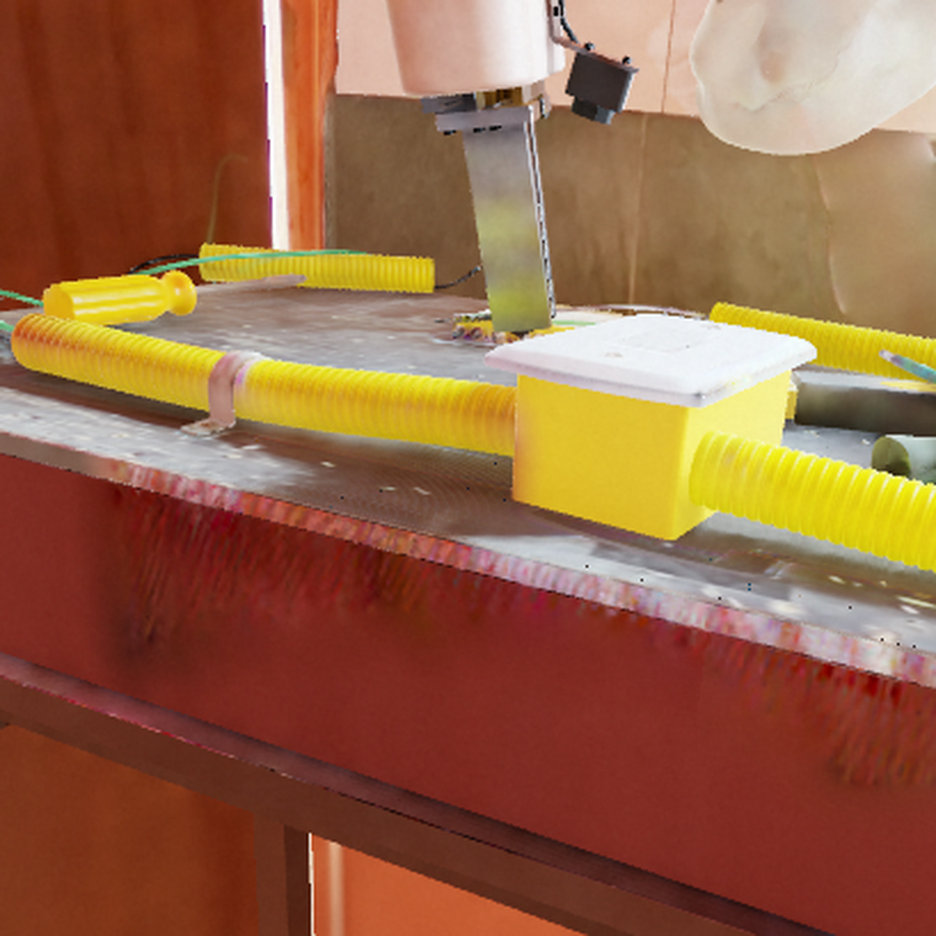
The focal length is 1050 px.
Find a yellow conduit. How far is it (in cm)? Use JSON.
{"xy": [257, 392], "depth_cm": 39.1}
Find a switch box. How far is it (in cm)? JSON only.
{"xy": [605, 468], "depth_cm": 33.0}
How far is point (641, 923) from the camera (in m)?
0.31
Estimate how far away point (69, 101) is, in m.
0.88
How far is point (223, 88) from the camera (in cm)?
93.9
